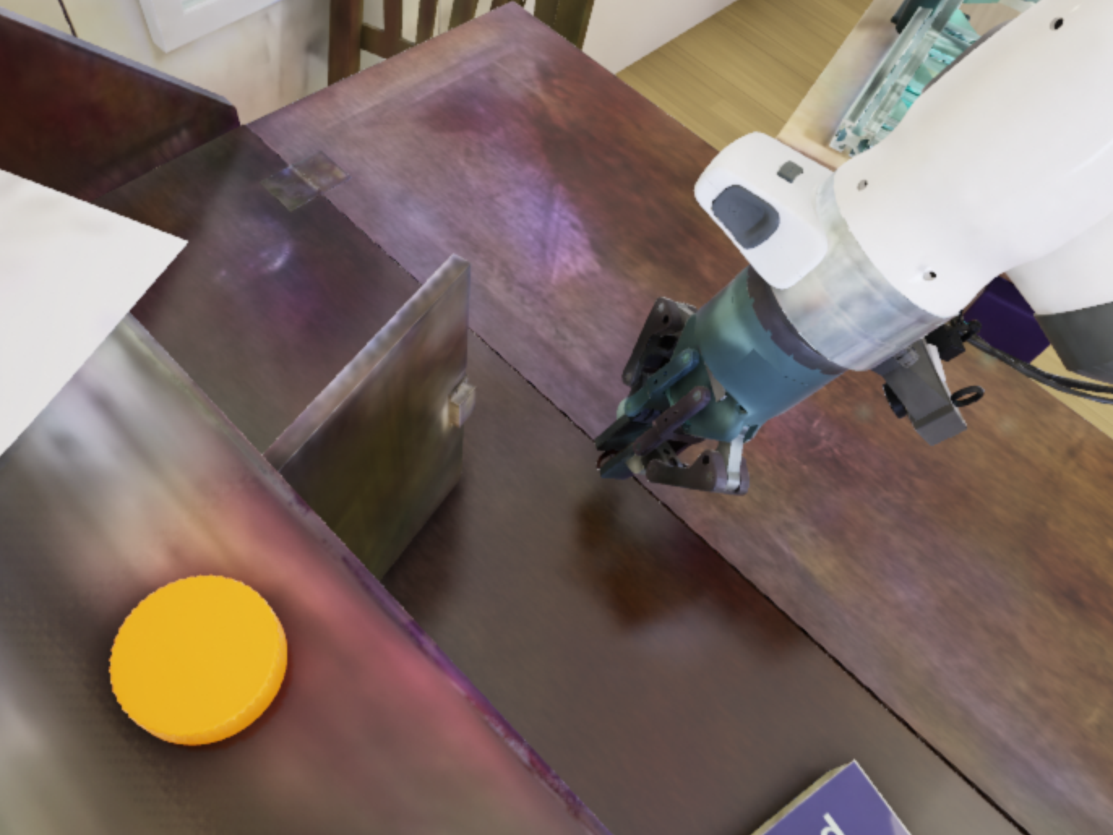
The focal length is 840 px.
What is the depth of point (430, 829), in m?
0.255
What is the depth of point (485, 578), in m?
0.561
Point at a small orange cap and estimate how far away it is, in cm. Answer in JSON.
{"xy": [221, 646], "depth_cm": 26.0}
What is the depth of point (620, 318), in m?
0.682
